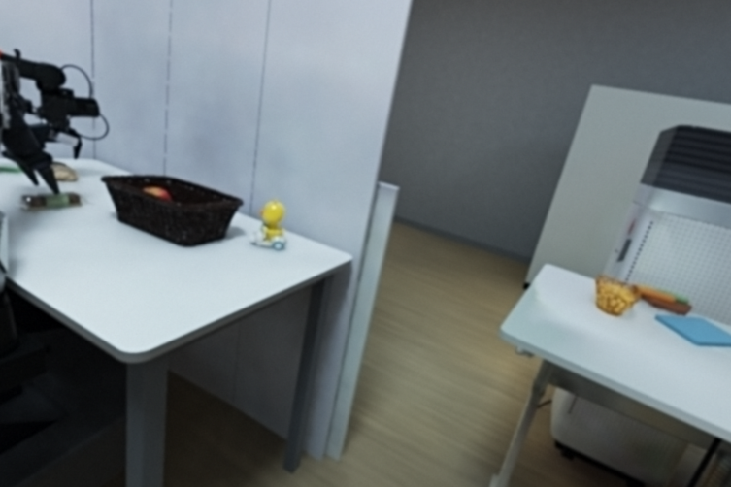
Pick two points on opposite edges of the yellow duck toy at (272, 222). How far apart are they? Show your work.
True span: about 11.5 cm
Endpoints: (267, 246), (277, 202)
Apparent span = sqrt((277 - 267)^2 + (246 - 202)^2) = 45 px
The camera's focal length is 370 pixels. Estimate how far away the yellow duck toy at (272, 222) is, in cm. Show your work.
Distance = focal length * true span / apparent span = 370 * 11.5 / 45 = 94.6 cm
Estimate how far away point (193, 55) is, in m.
1.143
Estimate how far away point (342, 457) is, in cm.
127.3
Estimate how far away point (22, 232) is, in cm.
75.9
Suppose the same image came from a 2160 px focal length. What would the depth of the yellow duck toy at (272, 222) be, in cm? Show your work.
Distance = focal length * true span / apparent span = 2160 * 11.5 / 45 = 552.0 cm
